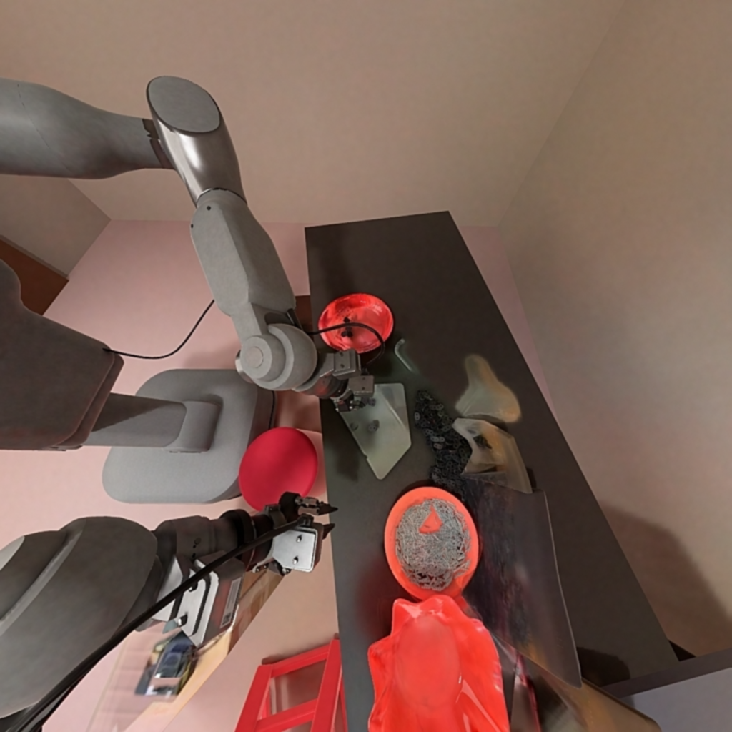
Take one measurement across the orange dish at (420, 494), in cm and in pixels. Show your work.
Real size ≈ 19.7 cm
Opposite edges: (384, 543), (478, 543)
Size in the image = 478 − 384 = 94 px
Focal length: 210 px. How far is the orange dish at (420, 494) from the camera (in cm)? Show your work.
Distance = focal length × real size / size in the image = 210 × 19.7 / 94 = 44.0 cm
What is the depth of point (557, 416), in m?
1.180
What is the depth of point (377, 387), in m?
0.601
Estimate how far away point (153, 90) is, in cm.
27.1
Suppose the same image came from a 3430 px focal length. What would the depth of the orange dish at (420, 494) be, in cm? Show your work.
Distance = focal length × real size / size in the image = 3430 × 19.7 / 94 = 718.8 cm
